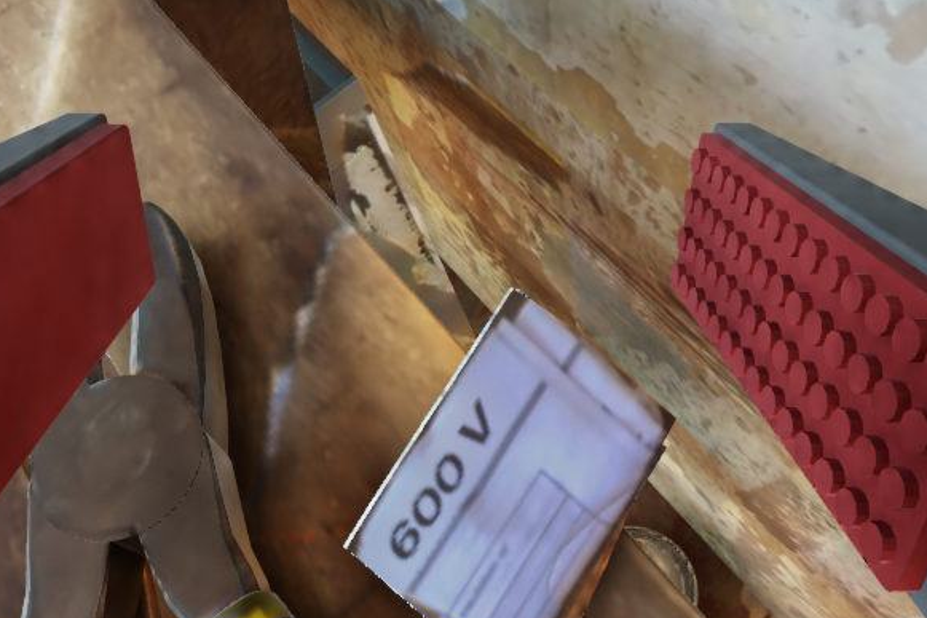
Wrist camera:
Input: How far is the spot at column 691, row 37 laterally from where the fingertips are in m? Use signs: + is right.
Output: 0.100
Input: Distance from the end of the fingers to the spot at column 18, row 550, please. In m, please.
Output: 0.103
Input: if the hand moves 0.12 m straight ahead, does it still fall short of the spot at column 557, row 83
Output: Yep
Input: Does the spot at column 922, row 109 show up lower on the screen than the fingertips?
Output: Nope
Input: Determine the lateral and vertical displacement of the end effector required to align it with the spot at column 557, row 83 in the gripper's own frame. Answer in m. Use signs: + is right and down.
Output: [0.072, 0.038]
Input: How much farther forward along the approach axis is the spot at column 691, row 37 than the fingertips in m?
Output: 0.192
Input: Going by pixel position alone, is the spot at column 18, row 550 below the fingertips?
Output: Yep
